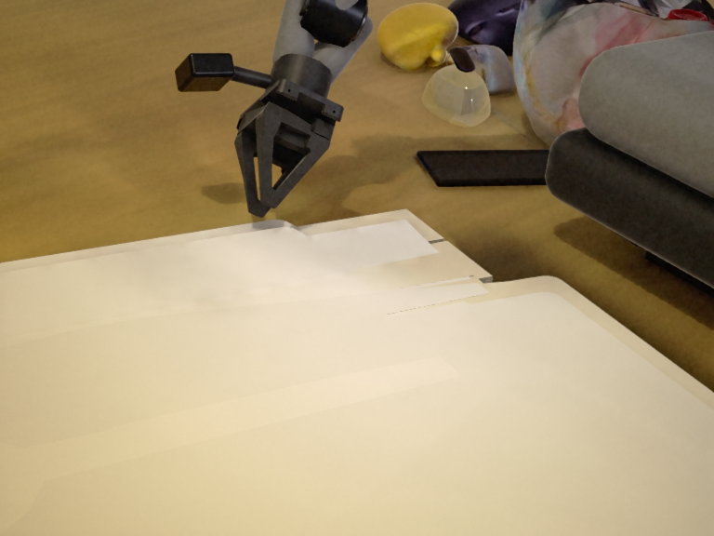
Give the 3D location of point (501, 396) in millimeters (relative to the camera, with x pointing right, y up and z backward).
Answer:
(109, -97, -1063)

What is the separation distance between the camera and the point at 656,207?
120.6cm

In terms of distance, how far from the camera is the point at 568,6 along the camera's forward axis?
1435mm

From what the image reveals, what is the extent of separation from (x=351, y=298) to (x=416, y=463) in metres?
0.232

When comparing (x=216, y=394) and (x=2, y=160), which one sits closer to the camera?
(x=216, y=394)

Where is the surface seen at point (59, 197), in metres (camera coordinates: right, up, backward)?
(-0.276, 0.065, -1.310)

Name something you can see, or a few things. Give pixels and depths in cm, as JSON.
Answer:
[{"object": "small translucent container", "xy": [447, 95], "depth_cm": 157.7}, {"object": "yellow rounded toy", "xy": [411, 50], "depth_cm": 170.4}, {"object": "black phone", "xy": [483, 172], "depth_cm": 144.9}]

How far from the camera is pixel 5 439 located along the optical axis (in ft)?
3.111

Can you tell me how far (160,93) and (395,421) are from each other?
673 mm

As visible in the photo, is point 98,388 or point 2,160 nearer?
point 98,388

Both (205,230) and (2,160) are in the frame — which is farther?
(2,160)

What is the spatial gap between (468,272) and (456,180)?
0.209m

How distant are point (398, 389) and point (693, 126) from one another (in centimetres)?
34.2

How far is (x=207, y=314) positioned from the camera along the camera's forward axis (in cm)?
112.4

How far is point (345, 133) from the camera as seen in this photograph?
4.996 ft

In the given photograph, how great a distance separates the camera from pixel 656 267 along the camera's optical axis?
1.317 meters

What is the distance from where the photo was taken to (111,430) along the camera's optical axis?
971mm

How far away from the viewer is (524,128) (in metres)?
1.592
